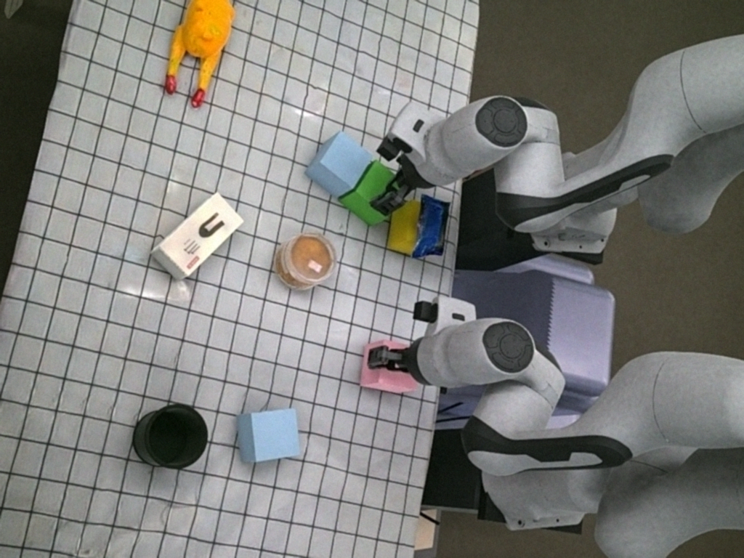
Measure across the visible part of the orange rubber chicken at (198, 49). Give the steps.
Actual size: about 7.7 cm
Edges: (172, 39), (219, 57)
Size in the image = sqrt((219 - 172)^2 + (57 - 39)^2) = 50 px
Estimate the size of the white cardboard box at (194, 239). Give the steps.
Actual size: about 13.6 cm
Edges: (164, 268), (230, 206)
Size in the image = sqrt((230 - 164)^2 + (268 - 206)^2) = 91 px
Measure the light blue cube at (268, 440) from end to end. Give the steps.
Actual size: about 7.1 cm
Edges: (265, 411), (270, 459)
Size in the image = sqrt((270 - 265)^2 + (459 - 411)^2) = 48 px
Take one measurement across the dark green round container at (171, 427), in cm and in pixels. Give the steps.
Actual size: about 8.7 cm
Edges: (170, 404), (170, 468)
Size in the image = 468 - 404 = 64 px
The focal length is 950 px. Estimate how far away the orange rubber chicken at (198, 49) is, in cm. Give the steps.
Distance from the camera = focal length * actual size / size in the image = 950 * 7.7 / 50 = 146.3 cm
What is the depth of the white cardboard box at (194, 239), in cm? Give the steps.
Distance from the camera = focal length * actual size / size in the image = 950 * 13.6 / 91 = 142.0 cm
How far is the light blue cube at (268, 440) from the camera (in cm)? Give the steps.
Distance from the camera = focal length * actual size / size in the image = 950 * 7.1 / 48 = 140.5 cm
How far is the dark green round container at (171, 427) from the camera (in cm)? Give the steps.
Distance from the camera = focal length * actual size / size in the image = 950 * 8.7 / 64 = 129.1 cm
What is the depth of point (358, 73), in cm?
165.1
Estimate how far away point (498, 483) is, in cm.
157.7
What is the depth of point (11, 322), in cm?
133.1
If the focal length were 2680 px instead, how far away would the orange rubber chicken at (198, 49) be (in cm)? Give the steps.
Distance from the camera = focal length * actual size / size in the image = 2680 * 7.7 / 50 = 412.7 cm
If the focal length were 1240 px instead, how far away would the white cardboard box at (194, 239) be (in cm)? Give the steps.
Distance from the camera = focal length * actual size / size in the image = 1240 * 13.6 / 91 = 185.3 cm
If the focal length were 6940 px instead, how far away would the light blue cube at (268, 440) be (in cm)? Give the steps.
Distance from the camera = focal length * actual size / size in the image = 6940 * 7.1 / 48 = 1026.5 cm
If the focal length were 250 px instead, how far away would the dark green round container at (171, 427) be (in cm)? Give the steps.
Distance from the camera = focal length * actual size / size in the image = 250 * 8.7 / 64 = 34.0 cm
